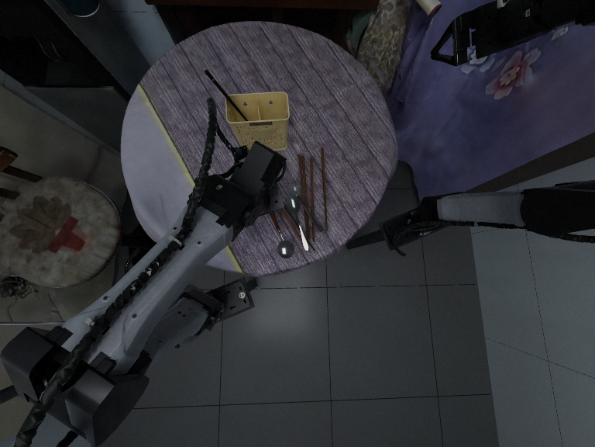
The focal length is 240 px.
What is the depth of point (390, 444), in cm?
127.8
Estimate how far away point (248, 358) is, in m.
1.321
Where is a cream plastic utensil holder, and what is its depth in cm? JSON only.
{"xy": [266, 116], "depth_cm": 64.7}
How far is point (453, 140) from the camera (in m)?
1.090
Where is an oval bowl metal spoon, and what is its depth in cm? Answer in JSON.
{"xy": [293, 206], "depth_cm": 68.4}
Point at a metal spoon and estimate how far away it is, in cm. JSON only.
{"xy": [289, 248], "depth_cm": 61.3}
